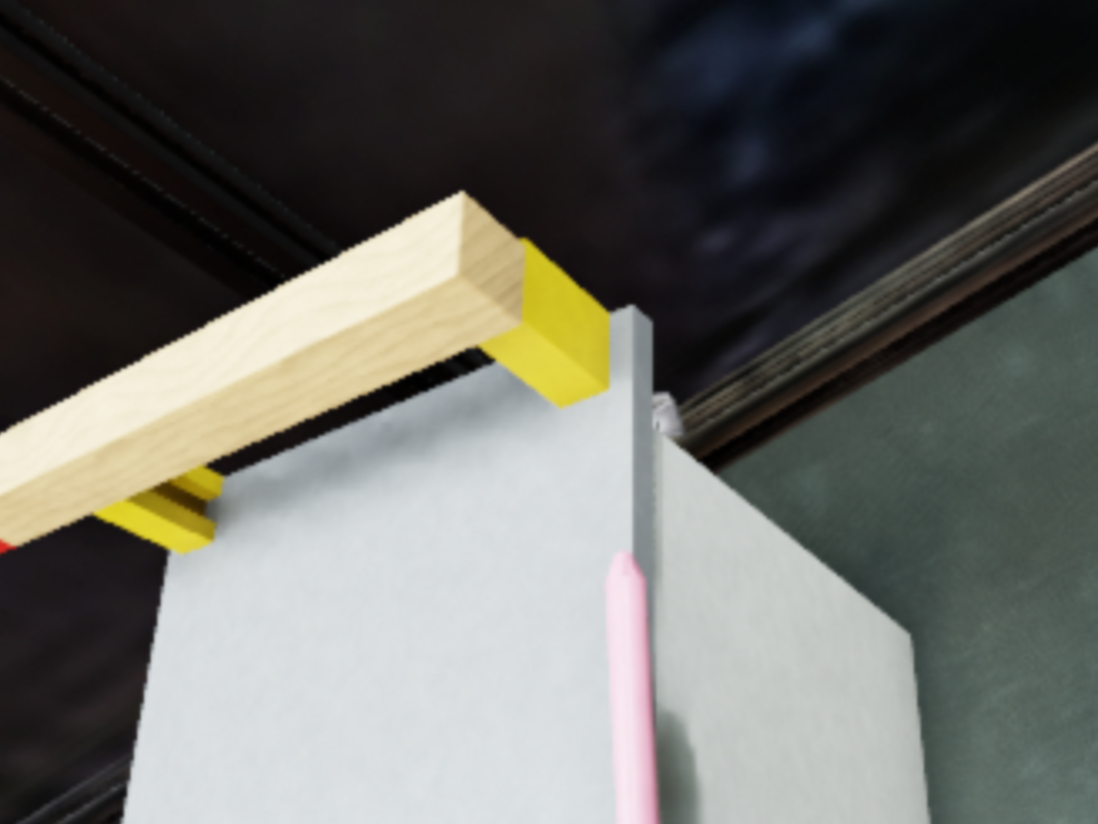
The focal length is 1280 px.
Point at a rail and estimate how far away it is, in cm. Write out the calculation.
Position in the image: (41, 467)
Endpoints: (181, 338), (234, 450)
Size in the image = √((234 − 181)² + (450 − 338)²) = 124 px
Real size ≈ 2.7 cm
Depth = focal length × real size / size in the image = 1280 × 2.7 / 124 = 27.9 cm
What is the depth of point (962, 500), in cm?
38.7
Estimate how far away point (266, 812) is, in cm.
28.6
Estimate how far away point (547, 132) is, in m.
0.349
